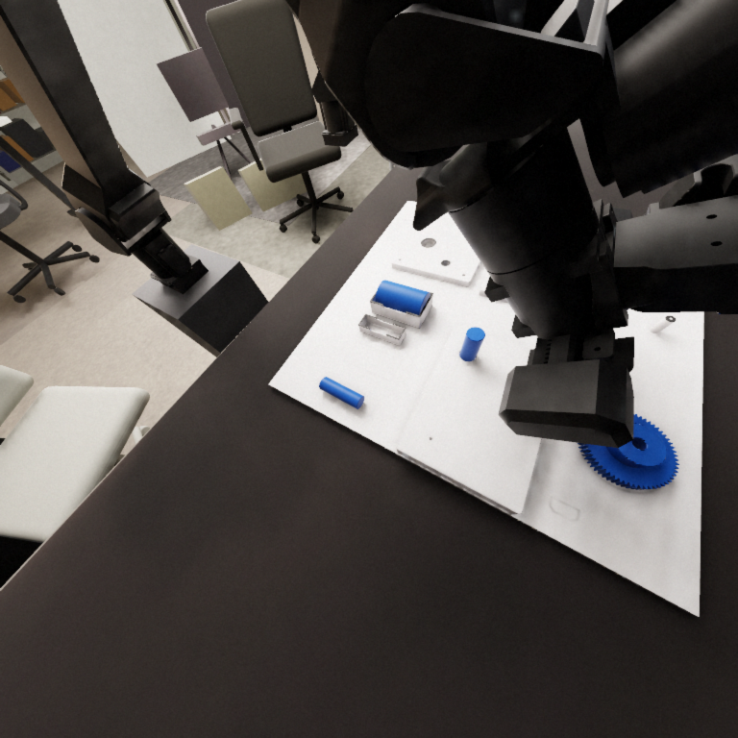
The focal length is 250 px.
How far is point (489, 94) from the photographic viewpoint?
8.3cm

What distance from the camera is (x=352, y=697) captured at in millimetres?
169

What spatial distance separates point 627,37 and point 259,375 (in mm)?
335

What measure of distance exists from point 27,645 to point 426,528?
0.354m

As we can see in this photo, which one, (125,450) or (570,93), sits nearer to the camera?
(570,93)

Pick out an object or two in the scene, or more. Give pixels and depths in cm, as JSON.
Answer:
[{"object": "chair", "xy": [312, 155], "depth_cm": 148.1}, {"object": "blue rod", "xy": [356, 403], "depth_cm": 24.8}, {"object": "blue disc", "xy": [638, 466], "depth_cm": 18.7}, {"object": "large blue cylinder", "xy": [400, 295], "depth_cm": 28.4}]

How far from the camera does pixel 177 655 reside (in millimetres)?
193

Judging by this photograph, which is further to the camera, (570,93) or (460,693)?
(460,693)

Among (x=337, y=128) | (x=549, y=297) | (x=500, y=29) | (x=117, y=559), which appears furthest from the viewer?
(x=337, y=128)

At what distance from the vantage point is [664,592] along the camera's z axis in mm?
166

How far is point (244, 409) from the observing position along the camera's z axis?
0.942 ft

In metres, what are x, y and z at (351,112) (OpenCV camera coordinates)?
(-0.008, -0.113, 0.109)

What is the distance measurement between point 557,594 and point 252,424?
301 mm

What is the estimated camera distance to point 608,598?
6.80 inches

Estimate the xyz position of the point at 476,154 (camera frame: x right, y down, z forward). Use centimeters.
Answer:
(5.1, -10.2, 11.7)

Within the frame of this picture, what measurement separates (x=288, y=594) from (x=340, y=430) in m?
0.137

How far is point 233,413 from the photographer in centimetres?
28.7

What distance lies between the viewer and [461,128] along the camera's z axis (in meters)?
0.093
